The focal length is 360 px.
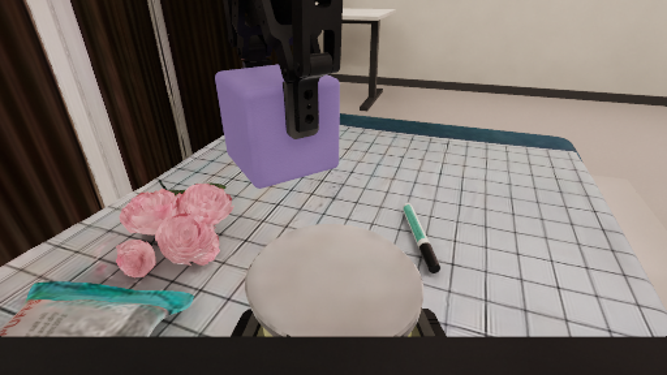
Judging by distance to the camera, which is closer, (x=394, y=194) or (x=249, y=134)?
(x=249, y=134)

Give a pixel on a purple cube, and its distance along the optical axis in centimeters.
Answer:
(246,97), 21.8 centimeters

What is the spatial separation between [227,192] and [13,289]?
0.939ft

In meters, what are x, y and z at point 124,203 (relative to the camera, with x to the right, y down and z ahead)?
(-0.330, 0.026, 0.565)

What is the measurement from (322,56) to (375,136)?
0.612m

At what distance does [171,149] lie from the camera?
1038mm

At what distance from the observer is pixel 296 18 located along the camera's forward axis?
18.6 cm

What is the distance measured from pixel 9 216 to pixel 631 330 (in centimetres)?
78.3

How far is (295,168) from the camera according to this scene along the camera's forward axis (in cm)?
25.8

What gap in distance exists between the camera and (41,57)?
0.527m

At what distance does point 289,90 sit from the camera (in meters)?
0.223

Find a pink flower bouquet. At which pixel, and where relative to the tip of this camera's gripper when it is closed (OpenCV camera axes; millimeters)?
(175, 229), offset (-177, -23, 196)

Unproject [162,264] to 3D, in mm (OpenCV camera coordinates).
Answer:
(-211, 96, 442)

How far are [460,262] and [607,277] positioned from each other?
0.543ft

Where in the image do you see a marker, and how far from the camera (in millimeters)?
(420, 232), 470 millimeters

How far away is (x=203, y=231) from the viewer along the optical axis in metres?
0.400

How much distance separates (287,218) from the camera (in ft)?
1.731

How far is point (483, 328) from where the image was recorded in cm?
35.8

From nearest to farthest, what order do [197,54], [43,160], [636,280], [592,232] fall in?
[636,280] → [592,232] → [43,160] → [197,54]

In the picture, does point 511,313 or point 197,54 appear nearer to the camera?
point 511,313
